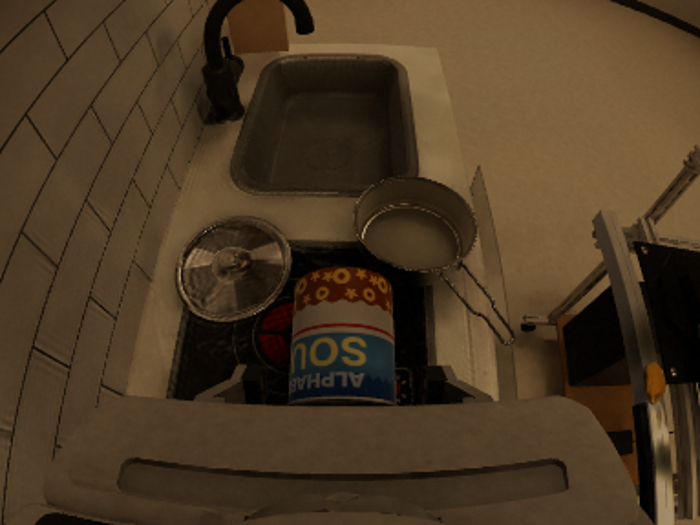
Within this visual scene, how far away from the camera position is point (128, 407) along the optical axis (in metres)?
0.13

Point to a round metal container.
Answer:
(432, 220)

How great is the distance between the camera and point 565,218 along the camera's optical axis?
1203 millimetres

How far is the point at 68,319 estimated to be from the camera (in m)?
0.20

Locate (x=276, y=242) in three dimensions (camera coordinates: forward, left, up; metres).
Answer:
(0.324, 0.059, 0.017)

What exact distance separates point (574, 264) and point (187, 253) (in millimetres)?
1152

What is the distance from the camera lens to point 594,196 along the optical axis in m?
1.26

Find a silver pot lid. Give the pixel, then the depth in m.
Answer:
(249, 271), 0.305 m

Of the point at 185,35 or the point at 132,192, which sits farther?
the point at 185,35

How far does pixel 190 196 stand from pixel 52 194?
177mm

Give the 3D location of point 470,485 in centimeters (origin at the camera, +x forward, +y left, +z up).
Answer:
(10.4, -3.7, -6.7)

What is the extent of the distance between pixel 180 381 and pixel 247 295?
0.08 metres

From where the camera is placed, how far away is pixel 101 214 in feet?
0.77

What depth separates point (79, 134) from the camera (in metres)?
0.20

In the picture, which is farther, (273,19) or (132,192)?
(273,19)

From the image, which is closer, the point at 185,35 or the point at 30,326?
the point at 30,326

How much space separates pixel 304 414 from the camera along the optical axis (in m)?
0.14

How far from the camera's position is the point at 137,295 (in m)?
0.29

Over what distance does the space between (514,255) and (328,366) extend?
1.05m
